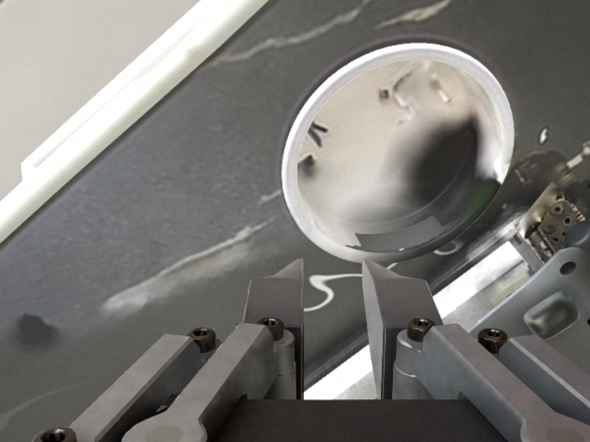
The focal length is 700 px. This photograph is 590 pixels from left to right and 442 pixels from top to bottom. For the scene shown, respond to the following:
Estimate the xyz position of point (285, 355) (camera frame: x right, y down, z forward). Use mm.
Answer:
(-2, 25, 133)

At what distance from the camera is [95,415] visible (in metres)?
0.097

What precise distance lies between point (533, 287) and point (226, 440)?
0.168 metres

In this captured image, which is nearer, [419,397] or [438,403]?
[438,403]

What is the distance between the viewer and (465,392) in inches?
4.39

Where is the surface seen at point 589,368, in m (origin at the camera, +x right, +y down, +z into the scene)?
(0.115, 0.058, 0.274)

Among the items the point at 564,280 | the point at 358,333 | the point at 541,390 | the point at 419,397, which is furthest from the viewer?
the point at 358,333

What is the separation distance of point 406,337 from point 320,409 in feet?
0.103

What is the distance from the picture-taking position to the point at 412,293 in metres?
0.158

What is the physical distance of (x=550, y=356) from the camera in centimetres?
11.2

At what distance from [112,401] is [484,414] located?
55 mm

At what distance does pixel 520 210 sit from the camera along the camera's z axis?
26.7cm

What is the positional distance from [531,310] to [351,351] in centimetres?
7.2

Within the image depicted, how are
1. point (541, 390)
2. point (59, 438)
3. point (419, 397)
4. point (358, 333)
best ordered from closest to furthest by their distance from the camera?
point (59, 438), point (541, 390), point (419, 397), point (358, 333)

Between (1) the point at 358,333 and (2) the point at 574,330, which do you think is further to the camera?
(1) the point at 358,333

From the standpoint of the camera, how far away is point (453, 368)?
0.377 ft

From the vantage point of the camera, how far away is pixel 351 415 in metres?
0.107

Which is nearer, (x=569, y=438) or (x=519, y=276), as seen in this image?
(x=569, y=438)

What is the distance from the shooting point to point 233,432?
103 millimetres

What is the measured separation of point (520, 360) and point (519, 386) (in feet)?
0.043

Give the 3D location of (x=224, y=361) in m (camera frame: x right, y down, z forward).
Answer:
(-0.011, 0.022, 0.111)

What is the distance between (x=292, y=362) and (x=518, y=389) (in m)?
0.047

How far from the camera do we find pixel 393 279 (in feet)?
0.544
